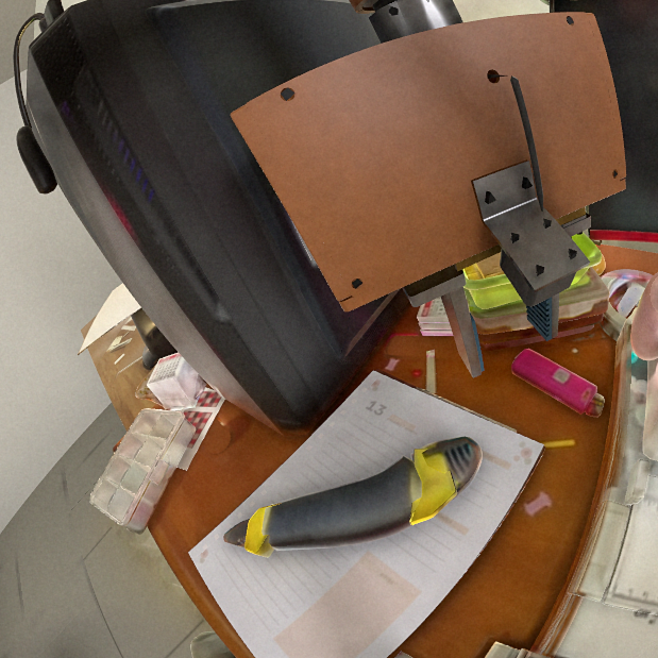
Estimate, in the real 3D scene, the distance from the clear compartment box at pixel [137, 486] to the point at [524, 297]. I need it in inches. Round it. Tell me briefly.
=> Best guess: 13 inches.
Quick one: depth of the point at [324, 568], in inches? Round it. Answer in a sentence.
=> Its depth is about 6 inches.
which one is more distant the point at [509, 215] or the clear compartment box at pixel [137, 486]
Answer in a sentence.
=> It's the clear compartment box at pixel [137, 486].
